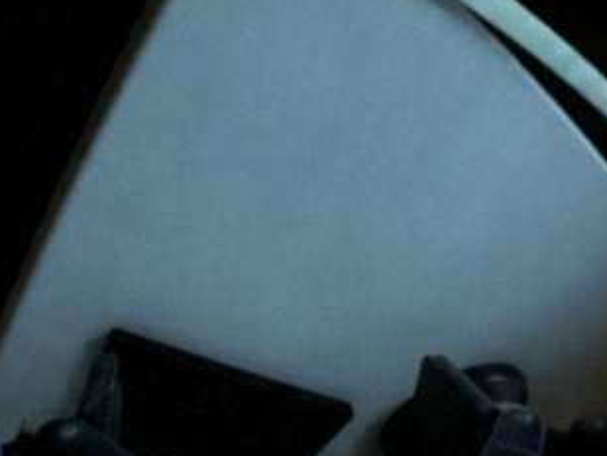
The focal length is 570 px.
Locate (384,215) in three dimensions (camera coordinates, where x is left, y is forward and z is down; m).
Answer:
(-0.028, 0.201, -0.004)

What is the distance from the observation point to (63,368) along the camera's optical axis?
208 millimetres

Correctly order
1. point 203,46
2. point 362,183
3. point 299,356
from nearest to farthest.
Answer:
point 203,46 < point 362,183 < point 299,356

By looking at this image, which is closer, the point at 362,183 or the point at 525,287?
the point at 362,183

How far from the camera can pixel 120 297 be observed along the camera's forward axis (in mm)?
192

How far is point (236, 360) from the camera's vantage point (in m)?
0.23

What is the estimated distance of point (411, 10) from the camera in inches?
6.12

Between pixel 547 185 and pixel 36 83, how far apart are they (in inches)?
8.95

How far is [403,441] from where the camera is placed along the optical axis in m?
0.29

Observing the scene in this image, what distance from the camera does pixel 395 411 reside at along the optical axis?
0.939 feet

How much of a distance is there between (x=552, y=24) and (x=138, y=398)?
22.09 inches

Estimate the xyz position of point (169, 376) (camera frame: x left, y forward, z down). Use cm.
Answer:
(5.1, 21.6, 5.9)

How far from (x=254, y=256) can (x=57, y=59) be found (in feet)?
0.44

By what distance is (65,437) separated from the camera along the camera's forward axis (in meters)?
0.10

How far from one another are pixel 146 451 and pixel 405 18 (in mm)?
214

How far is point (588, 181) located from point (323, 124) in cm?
12.4

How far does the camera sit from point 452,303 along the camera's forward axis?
0.799ft

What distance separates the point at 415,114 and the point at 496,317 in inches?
4.90

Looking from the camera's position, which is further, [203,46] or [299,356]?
[299,356]

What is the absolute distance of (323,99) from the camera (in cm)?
16.6

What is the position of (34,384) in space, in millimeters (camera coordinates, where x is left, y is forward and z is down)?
(108, 210, 65)

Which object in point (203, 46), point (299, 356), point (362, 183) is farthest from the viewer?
point (299, 356)
